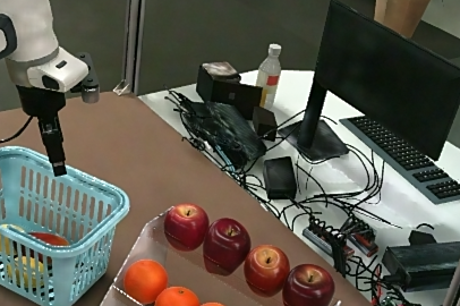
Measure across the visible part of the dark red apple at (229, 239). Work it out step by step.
Real size ≈ 8.1 cm
Endpoints: (215, 263), (239, 223)
Apparent size = √((239 - 215)² + (263 - 223)²) = 47 px
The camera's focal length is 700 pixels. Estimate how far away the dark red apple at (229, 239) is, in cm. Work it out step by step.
Distance = focal length × real size / apparent size = 700 × 8.1 / 47 = 120.6 cm
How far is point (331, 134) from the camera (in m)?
2.027
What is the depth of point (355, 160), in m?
1.946
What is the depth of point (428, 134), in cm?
155.0
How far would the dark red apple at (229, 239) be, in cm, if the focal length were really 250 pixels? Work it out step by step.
Distance = focal length × real size / apparent size = 250 × 8.1 / 47 = 43.1 cm
